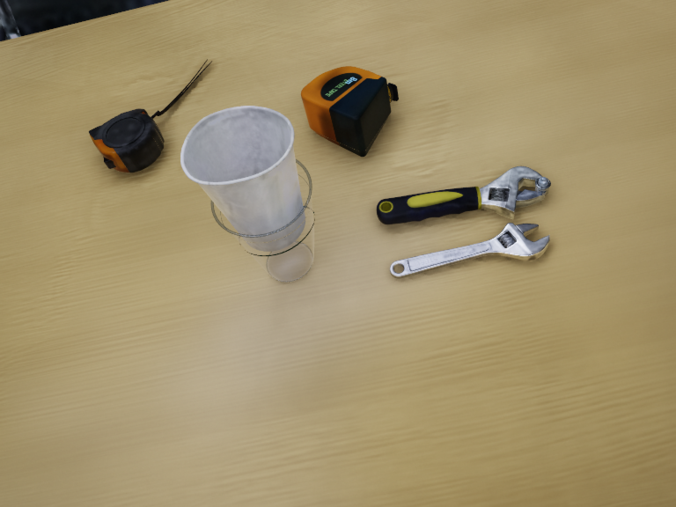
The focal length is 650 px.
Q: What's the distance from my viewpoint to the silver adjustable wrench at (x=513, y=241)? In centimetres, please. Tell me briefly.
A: 61.0 cm or so.
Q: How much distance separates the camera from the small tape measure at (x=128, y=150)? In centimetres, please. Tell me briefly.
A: Estimated at 72.3 cm.
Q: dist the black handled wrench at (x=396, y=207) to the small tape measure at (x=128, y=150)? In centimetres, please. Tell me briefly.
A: I'd say 31.0 cm.
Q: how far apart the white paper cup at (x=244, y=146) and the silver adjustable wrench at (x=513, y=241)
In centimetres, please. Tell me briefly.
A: 26.3 cm
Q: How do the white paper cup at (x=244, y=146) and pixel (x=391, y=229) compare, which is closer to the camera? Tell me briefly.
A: Closer: the white paper cup at (x=244, y=146)
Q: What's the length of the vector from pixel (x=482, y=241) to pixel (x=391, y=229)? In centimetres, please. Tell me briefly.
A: Straight line: 9.0 cm.
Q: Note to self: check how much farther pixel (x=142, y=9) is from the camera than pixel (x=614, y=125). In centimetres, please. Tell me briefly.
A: About 25.3 cm.
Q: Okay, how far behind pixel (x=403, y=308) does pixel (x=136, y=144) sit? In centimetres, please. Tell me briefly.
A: 12.5 cm farther.
